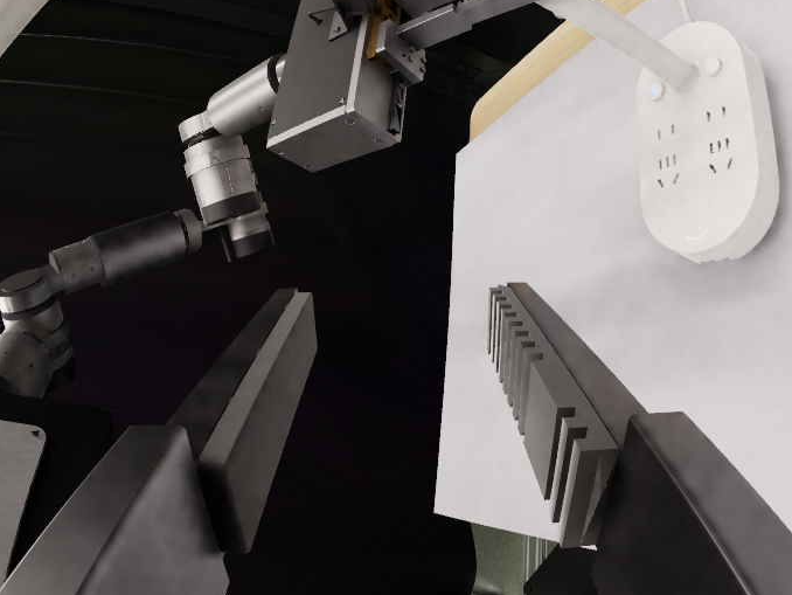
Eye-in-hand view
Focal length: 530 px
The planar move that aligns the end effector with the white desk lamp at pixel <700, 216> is nineteen centimetres right and zero centimetres up.
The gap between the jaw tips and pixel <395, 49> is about twenty-five centimetres.
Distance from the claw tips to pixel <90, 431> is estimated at thirty-four centimetres.
